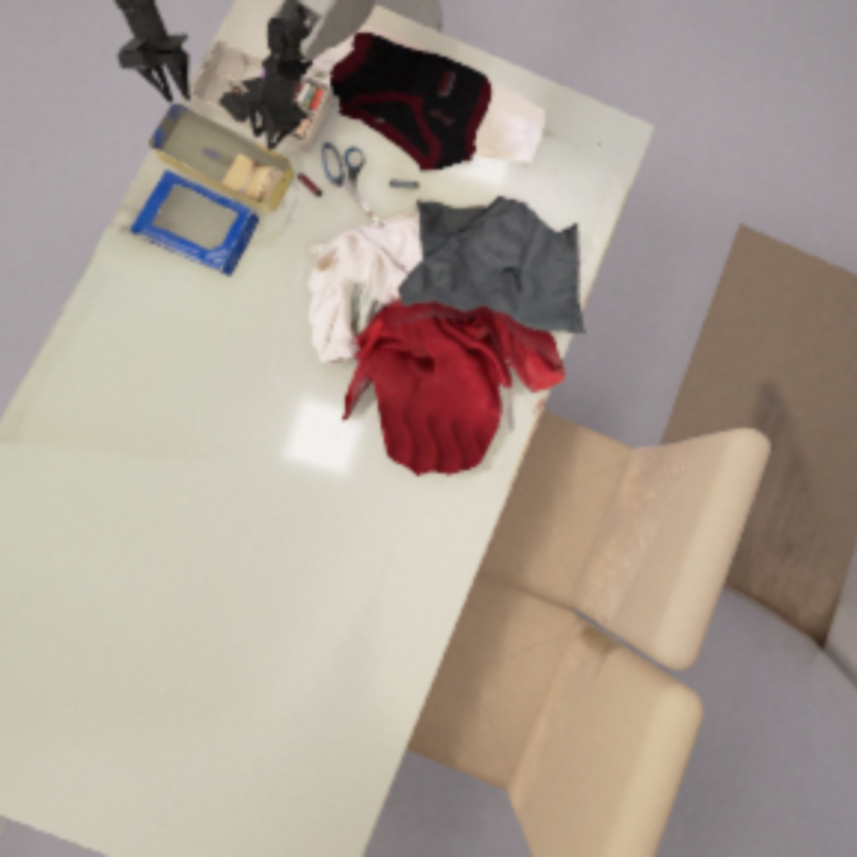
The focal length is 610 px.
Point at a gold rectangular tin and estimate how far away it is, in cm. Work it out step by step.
Pixel: (206, 150)
Edge pixels: (158, 125), (286, 190)
Apparent size = √((286 - 158)² + (190 - 125)²) = 144 px
True size ≈ 28.0 cm
Distance = focal length × true size / apparent size = 610 × 28.0 / 144 = 118.6 cm
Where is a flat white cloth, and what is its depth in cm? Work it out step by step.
Pixel: (519, 117)
Edge pixels: (483, 119), (541, 137)
Apparent size = √((541 - 483)² + (137 - 119)²) = 61 px
True size ≈ 13.1 cm
Distance = focal length × true size / apparent size = 610 × 13.1 / 61 = 131.0 cm
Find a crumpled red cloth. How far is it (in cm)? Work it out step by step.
Pixel: (435, 424)
Edge pixels: (437, 472), (471, 309)
Apparent size = √((471 - 437)² + (472 - 309)²) = 167 px
True size ≈ 33.1 cm
Distance = focal length × true size / apparent size = 610 × 33.1 / 167 = 120.9 cm
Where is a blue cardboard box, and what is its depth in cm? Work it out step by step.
Pixel: (174, 209)
Edge pixels: (180, 255), (210, 190)
Apparent size = √((210 - 180)² + (255 - 190)²) = 72 px
True size ≈ 14.3 cm
Distance = focal length × true size / apparent size = 610 × 14.3 / 72 = 121.2 cm
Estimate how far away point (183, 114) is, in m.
1.245
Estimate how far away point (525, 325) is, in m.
1.230
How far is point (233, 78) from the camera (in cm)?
123.8
